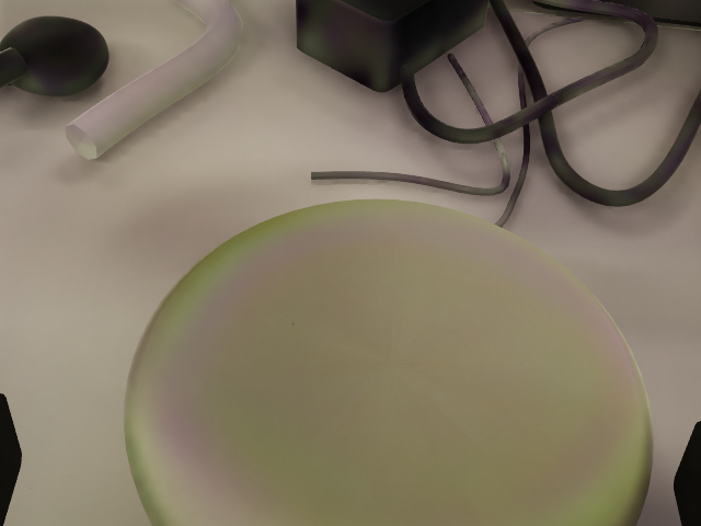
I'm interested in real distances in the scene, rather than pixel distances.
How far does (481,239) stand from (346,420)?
4.5 centimetres

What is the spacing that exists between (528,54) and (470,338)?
235 millimetres

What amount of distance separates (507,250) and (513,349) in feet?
0.072

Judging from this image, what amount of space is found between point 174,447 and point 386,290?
0.043 metres

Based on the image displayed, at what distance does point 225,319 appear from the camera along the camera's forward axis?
0.122m

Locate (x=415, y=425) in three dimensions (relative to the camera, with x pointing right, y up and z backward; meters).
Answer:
(0.010, -0.024, -0.110)

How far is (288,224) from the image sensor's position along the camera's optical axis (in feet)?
0.451

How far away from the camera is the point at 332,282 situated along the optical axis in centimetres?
12.8

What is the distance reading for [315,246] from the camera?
134mm

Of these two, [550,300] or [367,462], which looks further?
[550,300]

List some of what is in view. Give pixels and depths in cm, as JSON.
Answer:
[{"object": "black rounded bulb", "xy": [77, 45], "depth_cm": 29.5}]

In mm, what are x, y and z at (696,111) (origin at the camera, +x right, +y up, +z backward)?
(139, 61, -302)

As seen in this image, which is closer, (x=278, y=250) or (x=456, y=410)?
(x=456, y=410)

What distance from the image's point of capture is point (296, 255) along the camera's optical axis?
132mm

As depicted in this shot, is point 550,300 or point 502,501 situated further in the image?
point 550,300

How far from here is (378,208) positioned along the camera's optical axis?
14.1 centimetres

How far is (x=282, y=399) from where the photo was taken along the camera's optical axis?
0.112 m

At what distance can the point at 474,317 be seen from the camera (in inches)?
4.89
